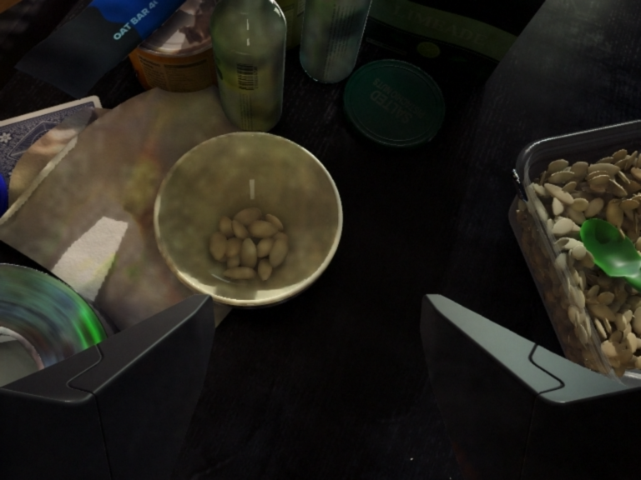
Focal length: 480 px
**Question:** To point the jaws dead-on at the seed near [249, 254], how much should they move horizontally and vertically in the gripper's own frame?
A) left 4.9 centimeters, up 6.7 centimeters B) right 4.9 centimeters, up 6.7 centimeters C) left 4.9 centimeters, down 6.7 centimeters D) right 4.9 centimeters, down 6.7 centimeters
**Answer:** C)

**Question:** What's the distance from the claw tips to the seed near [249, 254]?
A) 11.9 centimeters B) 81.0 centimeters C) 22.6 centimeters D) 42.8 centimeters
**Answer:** C)

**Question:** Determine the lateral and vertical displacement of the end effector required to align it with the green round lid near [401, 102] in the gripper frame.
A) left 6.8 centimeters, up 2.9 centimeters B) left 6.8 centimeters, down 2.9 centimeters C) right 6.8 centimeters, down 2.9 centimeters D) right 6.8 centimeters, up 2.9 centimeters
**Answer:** D)

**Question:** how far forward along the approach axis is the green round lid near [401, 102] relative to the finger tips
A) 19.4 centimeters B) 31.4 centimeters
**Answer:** B)

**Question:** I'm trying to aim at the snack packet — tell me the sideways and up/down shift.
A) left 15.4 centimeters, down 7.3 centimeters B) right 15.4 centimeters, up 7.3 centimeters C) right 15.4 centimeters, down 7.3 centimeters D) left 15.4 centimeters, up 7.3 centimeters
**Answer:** D)

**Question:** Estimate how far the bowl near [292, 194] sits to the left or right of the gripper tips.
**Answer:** left 1.9 centimeters

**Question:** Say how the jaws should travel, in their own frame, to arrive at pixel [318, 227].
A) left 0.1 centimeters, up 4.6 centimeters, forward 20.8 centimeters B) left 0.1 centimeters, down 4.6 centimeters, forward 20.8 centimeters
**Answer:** B)

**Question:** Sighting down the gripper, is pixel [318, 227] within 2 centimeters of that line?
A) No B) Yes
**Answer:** A)

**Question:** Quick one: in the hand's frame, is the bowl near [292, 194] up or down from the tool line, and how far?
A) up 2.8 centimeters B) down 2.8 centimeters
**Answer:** B)

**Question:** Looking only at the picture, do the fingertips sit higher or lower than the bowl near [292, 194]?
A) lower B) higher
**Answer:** A)

